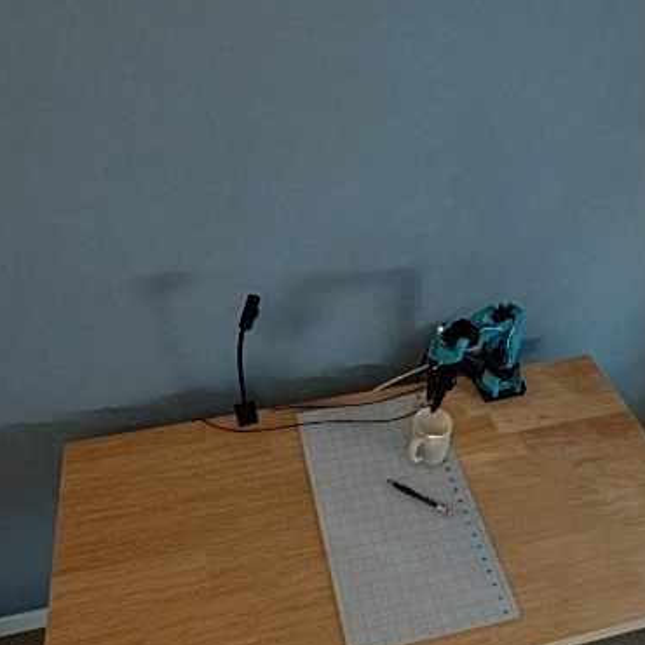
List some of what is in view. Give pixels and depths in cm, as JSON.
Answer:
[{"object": "grey cutting mat", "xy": [410, 553], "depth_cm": 124.4}, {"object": "white mug", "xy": [429, 424], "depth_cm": 140.7}]

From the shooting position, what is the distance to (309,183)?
4.284 feet

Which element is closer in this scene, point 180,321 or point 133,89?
point 133,89

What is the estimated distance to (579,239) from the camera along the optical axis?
1538 millimetres

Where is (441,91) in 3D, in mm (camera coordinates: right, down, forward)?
(221, -425, 1236)

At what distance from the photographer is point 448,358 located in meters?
1.284

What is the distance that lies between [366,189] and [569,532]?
2.517 ft

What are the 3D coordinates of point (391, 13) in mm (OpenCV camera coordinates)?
(116, -517, 1128)

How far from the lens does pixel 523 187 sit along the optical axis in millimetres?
1411

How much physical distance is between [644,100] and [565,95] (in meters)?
0.181

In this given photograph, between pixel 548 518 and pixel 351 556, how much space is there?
1.278 feet

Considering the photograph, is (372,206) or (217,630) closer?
(217,630)

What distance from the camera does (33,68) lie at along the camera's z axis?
42.54 inches

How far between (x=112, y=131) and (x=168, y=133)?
0.091 meters

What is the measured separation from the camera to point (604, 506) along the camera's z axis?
130.8 cm

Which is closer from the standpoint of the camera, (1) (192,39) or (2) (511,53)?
(1) (192,39)

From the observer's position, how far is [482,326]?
1.305 meters

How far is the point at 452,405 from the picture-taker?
1.515 m
